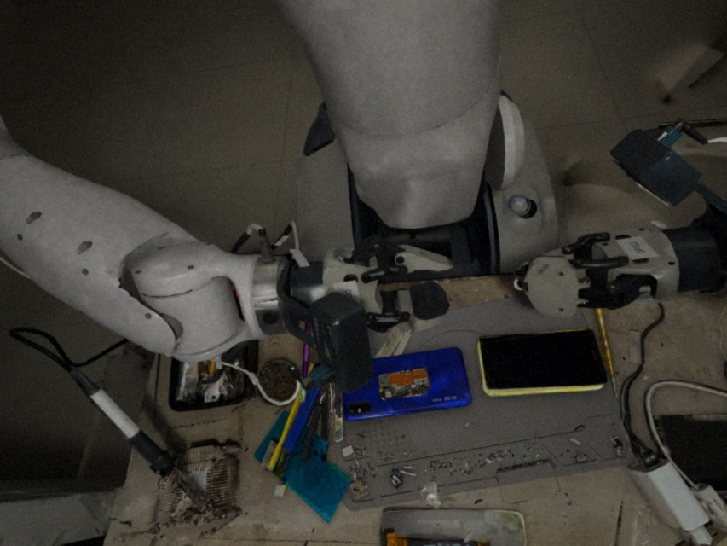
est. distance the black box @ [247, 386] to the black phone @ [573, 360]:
41cm.
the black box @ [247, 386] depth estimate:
51cm.
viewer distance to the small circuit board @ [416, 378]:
51cm.
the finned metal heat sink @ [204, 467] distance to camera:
49cm.
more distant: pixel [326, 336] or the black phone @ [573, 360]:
The black phone @ [573, 360].
